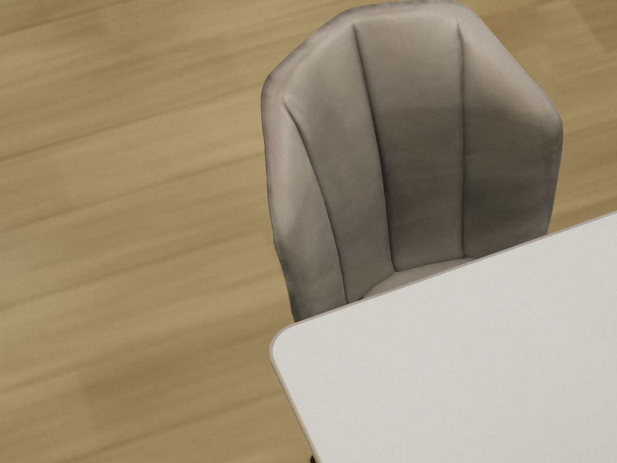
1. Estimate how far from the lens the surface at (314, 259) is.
~2.25 m.
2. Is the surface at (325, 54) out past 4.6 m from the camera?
No.
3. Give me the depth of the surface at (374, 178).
~2.33 m.
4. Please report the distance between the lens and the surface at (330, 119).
~2.23 m.
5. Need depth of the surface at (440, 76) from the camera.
~2.26 m.
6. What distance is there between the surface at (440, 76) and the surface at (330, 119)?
~0.18 m.
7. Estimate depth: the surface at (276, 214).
~2.16 m.
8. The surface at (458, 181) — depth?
~2.36 m.
